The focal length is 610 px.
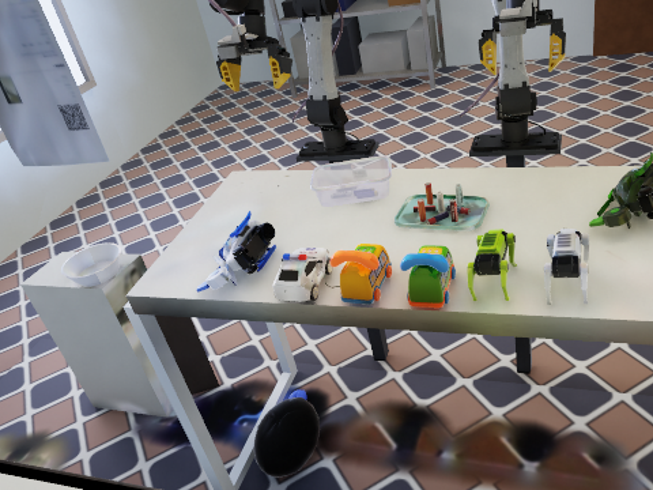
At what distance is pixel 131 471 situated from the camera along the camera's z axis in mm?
1859

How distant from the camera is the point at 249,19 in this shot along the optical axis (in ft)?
4.084

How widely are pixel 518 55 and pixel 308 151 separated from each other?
588mm

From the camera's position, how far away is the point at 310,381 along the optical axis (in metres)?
2.010

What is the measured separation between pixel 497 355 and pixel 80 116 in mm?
1420

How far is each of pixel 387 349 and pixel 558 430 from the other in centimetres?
59.1

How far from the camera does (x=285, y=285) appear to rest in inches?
43.22

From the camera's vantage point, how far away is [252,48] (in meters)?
1.244

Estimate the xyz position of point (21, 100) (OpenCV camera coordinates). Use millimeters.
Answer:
(-517, -246, 1067)

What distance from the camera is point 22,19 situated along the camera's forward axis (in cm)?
96.5

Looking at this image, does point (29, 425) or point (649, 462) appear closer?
point (649, 462)

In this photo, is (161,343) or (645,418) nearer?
(161,343)

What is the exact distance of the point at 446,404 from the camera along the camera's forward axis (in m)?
1.810

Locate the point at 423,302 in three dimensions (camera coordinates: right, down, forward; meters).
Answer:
(0.164, 0.097, 1.028)

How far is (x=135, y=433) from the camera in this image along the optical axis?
6.515 ft

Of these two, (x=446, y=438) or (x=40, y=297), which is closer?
(x=446, y=438)

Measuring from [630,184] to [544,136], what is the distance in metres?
0.352
